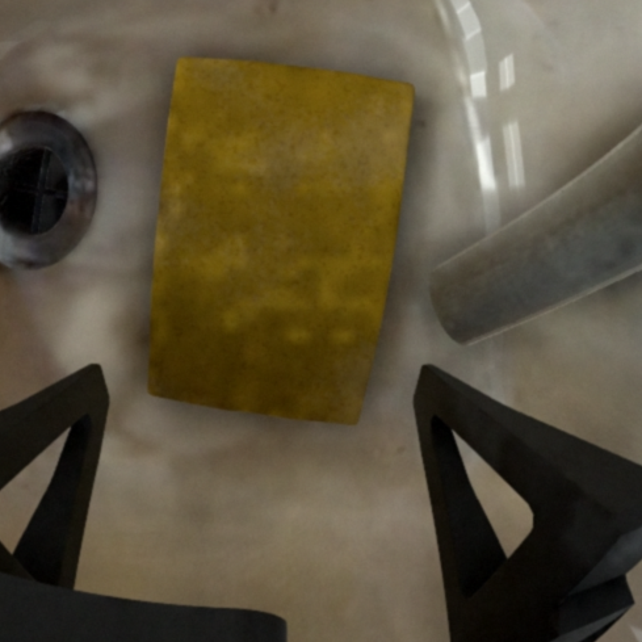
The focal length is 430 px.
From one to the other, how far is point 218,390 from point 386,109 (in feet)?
0.330

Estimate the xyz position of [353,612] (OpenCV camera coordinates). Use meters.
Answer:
(0.015, 0.100, 0.126)

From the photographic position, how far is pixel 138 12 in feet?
0.361

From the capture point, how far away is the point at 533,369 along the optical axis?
0.471 ft

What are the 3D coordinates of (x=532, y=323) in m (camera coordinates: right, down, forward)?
(0.075, 0.001, 0.140)

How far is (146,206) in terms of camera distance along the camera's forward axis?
0.457 feet

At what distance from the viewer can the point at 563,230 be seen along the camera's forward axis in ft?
0.293

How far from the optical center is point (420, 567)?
0.141 m

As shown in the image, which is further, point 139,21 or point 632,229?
point 139,21

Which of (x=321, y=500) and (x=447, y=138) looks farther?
(x=321, y=500)

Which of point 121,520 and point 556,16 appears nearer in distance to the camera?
point 556,16

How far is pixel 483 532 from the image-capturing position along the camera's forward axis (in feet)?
0.310

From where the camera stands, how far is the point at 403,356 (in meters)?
0.160

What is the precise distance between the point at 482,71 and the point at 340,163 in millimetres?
64

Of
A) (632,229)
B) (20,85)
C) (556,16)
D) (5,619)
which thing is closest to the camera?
(5,619)

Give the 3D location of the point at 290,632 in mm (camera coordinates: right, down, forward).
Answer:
(-6, 104, 119)

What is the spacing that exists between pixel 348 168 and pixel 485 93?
5.9cm

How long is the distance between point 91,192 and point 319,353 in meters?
0.100

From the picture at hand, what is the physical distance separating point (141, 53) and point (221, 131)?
5.0 centimetres

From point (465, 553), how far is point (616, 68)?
0.130m

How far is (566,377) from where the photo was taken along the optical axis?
13.2 cm

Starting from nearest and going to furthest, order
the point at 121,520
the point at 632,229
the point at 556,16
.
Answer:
1. the point at 632,229
2. the point at 556,16
3. the point at 121,520

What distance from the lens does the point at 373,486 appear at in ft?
0.540
